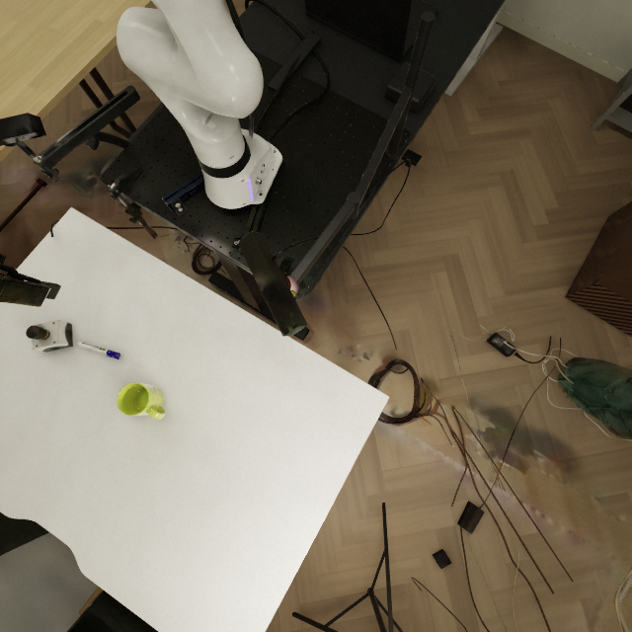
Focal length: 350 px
please estimate depth for the emergency stop button box at (x=52, y=337)
Use metres. Answer: Approx. 1.00 metres
Say the depth of the yellow green cup at (x=144, y=404). Use metres. Answer: Approx. 1.01 metres
Could you estimate how far the power brick at (x=469, y=514) is from the camera in metres? Answer: Approx. 1.57 metres
what depth is pixel (x=156, y=472) at
Use metres. Answer: Approx. 0.97 metres
Could you estimate how far pixel (x=355, y=586) is from the camera in metres? Answer: Approx. 1.53 metres
Give me the range from the camera to pixel (x=90, y=322). Use metres. Answer: Approx. 1.07 metres
Tell me how much more distant pixel (x=426, y=398) is than pixel (x=261, y=509). Use metres. Answer: Approx. 0.78 metres
Given 4.3 metres, is pixel (x=222, y=285) nearer the camera than that? Answer: Yes
